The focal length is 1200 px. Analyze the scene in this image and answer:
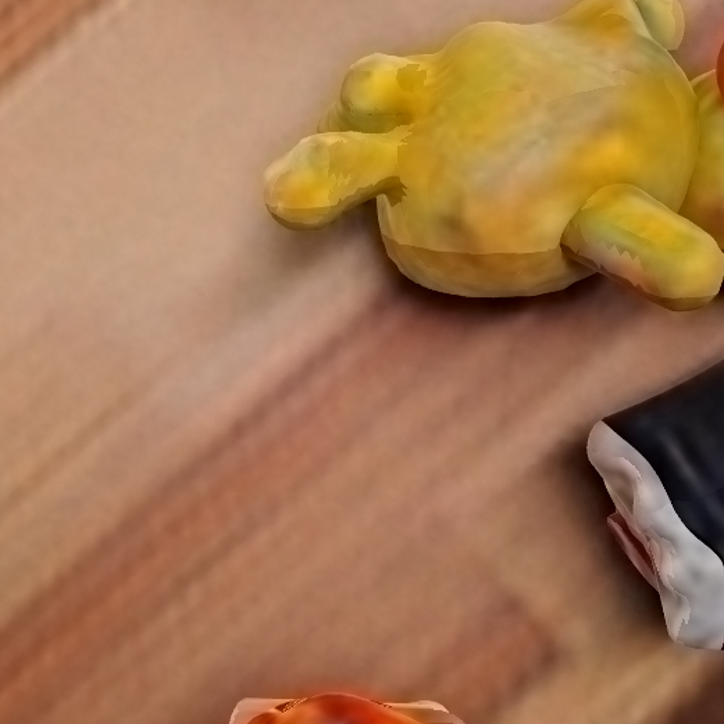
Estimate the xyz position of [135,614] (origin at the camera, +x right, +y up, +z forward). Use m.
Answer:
(-0.034, -0.038, 0.175)

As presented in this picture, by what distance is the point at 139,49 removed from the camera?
0.18m

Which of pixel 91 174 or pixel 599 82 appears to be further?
pixel 91 174

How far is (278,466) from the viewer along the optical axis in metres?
0.18

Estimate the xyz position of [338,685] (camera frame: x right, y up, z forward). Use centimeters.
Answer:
(-0.3, -4.8, 17.6)

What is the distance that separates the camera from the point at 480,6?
189 millimetres

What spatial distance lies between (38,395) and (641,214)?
8.9 centimetres

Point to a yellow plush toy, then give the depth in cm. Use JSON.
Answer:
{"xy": [671, 161], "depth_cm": 15.8}

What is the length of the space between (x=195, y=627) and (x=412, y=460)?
0.04 meters

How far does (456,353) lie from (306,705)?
0.08 m

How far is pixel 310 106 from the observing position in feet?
0.61

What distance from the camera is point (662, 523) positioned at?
5.91 inches

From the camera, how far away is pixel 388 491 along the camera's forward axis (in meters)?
0.18

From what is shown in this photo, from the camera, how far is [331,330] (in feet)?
0.60

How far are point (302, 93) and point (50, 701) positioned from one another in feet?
0.32

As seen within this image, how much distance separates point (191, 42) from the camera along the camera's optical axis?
0.18 meters
